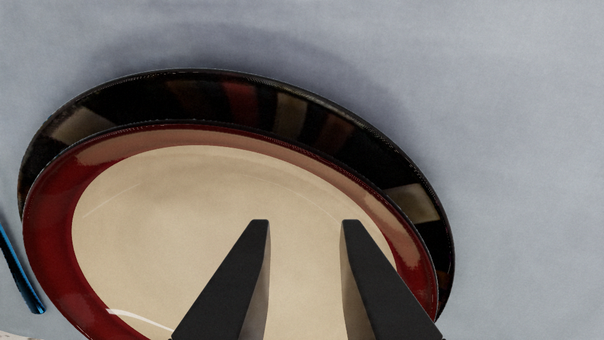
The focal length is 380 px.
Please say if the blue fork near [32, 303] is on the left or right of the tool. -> I'm going with left.
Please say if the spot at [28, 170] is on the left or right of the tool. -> I'm going with left.
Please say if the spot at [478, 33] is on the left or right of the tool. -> I'm going with right.
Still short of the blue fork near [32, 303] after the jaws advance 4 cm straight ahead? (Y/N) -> Y
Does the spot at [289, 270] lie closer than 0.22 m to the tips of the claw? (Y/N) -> Y
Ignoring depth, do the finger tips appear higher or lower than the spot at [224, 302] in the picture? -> In the picture, the finger tips appear higher than the spot at [224, 302].
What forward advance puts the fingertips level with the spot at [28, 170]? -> Still 7.4 cm.
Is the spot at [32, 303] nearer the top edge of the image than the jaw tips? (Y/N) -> N.
